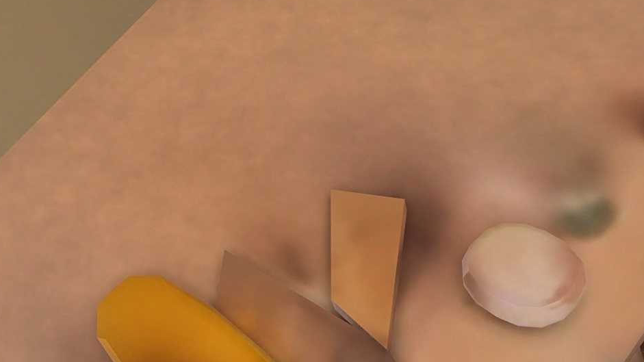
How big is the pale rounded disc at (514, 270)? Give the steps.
Real size ~ 8.4 cm
Edge pixels: (468, 247), (578, 302)
Size in pixels = sqrt((578 - 468)**2 + (302 - 247)**2) = 123 px
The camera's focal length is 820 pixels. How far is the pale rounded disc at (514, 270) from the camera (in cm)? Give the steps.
Depth = focal length * real size / size in pixels = 820 * 8.4 / 123 = 56.0 cm
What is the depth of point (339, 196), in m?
0.686
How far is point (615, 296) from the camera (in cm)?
58.8
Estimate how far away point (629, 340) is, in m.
0.569
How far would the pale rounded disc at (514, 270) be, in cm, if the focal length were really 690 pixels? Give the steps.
Depth = focal length * real size / size in pixels = 690 * 8.4 / 123 = 47.1 cm
